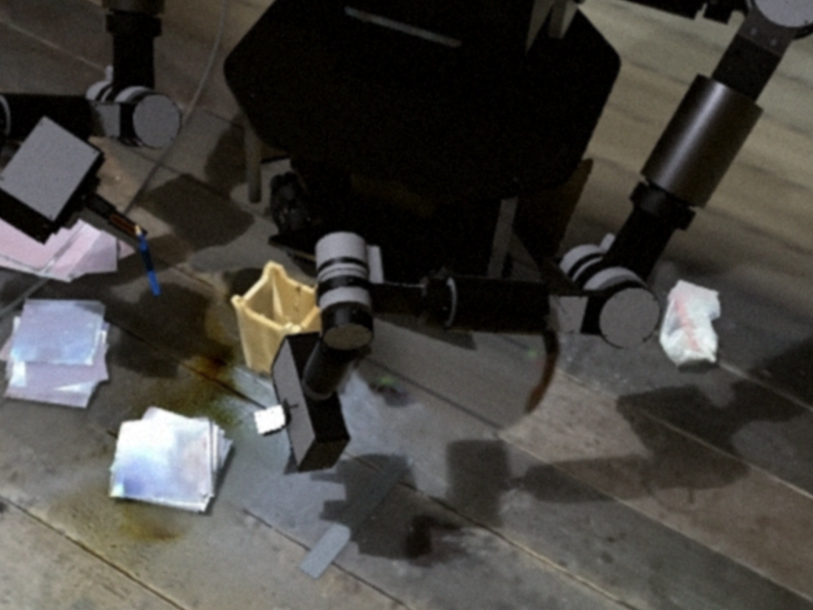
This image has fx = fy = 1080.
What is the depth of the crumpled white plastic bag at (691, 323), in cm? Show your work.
True span ~ 8.2 cm
Endpoints: (661, 323), (711, 323)
Span in the image = 711 - 661 = 50 px
Depth = focal length * true span / span in the image = 1080 * 8.2 / 50 = 177.1 cm
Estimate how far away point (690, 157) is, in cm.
120.0
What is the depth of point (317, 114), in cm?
147.6
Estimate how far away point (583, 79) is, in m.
1.585
